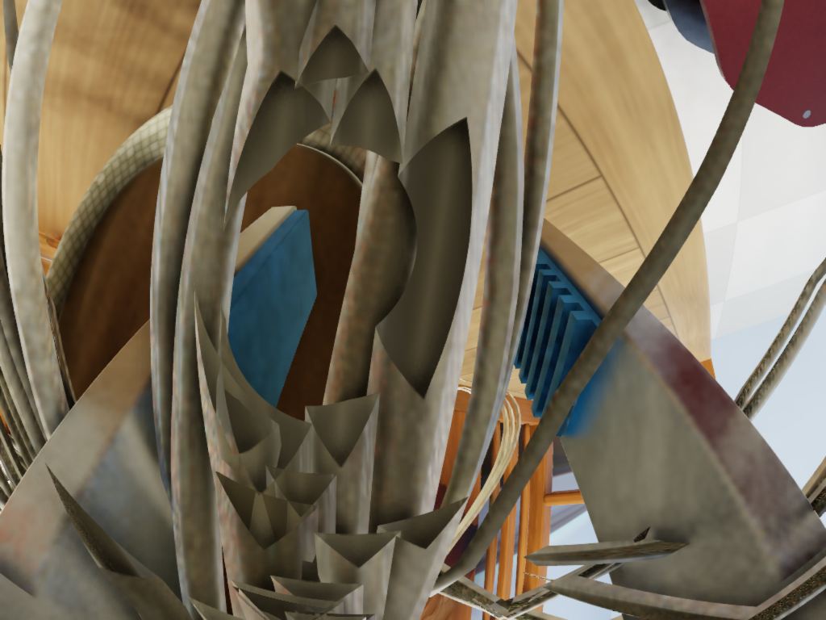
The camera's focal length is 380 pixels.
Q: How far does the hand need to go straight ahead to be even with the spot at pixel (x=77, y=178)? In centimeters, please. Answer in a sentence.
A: The gripper's remaining advance to be level with the spot at pixel (x=77, y=178) is 13.6 centimeters.
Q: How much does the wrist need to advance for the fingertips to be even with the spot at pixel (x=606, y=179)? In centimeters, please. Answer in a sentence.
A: The forward distance from the fingertips along the tool axis to the spot at pixel (x=606, y=179) is 15.2 centimeters.
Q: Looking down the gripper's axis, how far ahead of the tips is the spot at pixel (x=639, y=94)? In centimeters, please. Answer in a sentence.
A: The along-axis distance from the fingertips to the spot at pixel (x=639, y=94) works out to 11.0 centimeters.
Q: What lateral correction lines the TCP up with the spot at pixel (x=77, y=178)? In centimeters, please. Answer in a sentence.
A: Lining my fingers up with the spot at pixel (x=77, y=178) takes a sideways move of 23.4 centimeters to the left.
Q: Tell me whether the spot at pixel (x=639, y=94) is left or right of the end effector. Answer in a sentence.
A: Relative to the gripper, the spot at pixel (x=639, y=94) is on the right.
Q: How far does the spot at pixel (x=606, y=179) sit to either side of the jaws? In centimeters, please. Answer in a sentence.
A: Relative to the jaws, the side-to-side position of the spot at pixel (x=606, y=179) is 13.8 centimeters to the right.
